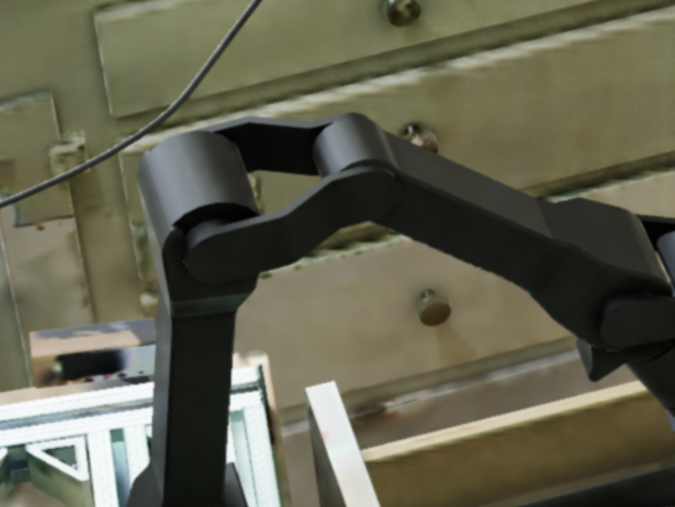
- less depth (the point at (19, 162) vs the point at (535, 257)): the point at (535, 257)
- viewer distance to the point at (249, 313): 3.00 m
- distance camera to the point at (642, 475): 2.43 m
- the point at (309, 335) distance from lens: 3.03 m
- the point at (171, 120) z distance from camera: 2.85 m
